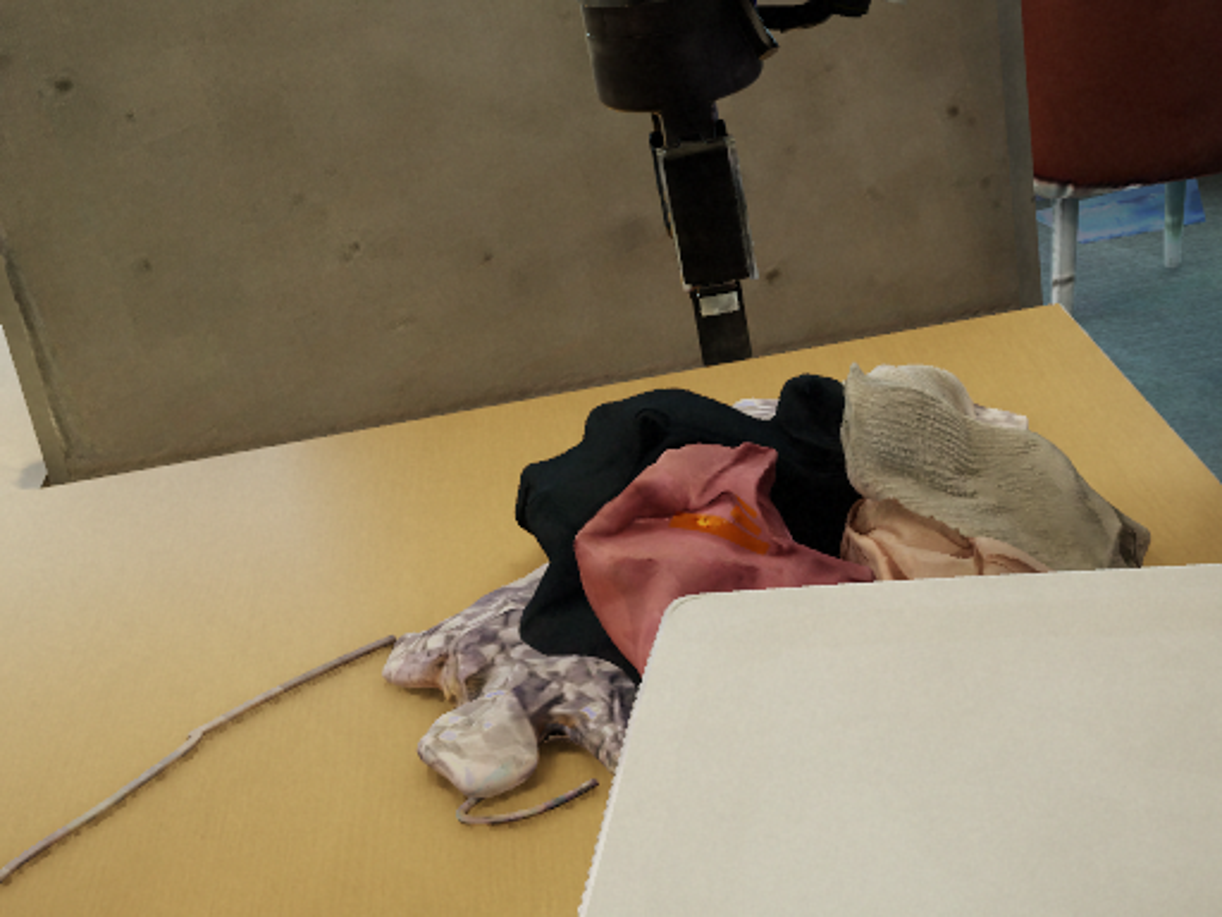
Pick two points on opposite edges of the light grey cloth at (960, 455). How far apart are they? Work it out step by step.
Real size ~ 16.6 cm
Edges: (845, 411), (1143, 525)
Size in pixels = sqrt((1143 - 845)**2 + (525 - 411)**2) = 319 px
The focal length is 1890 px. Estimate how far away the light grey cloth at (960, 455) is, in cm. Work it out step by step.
Depth = focal length * real size / size in pixels = 1890 * 16.6 / 319 = 98.4 cm
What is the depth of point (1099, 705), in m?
0.661
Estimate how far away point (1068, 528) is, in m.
0.950
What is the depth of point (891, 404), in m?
0.970
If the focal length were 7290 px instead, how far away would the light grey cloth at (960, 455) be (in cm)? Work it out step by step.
Depth = focal length * real size / size in pixels = 7290 * 16.6 / 319 = 379.4 cm
